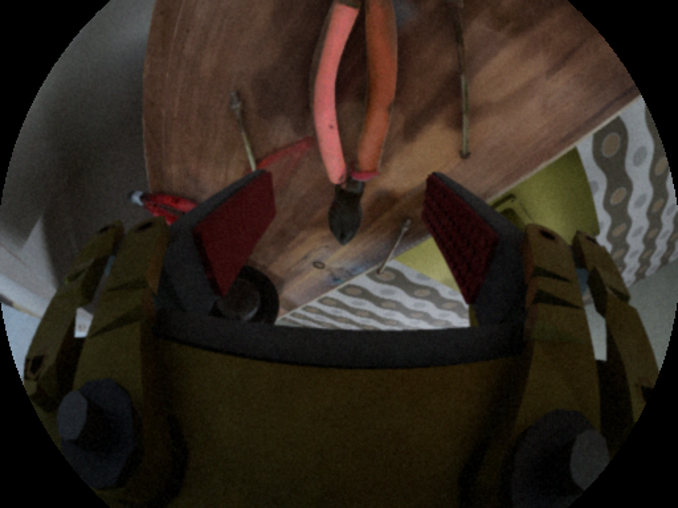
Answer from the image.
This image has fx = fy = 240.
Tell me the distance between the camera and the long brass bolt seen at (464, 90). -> 0.104 m.
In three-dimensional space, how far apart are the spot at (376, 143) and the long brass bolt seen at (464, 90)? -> 0.069 m.
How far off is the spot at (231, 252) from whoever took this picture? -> 0.065 m.
